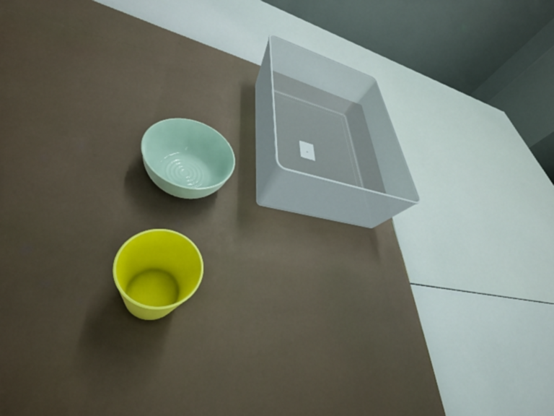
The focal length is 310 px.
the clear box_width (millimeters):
258
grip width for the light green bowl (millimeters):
120
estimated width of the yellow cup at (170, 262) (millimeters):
78
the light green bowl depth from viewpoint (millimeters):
450
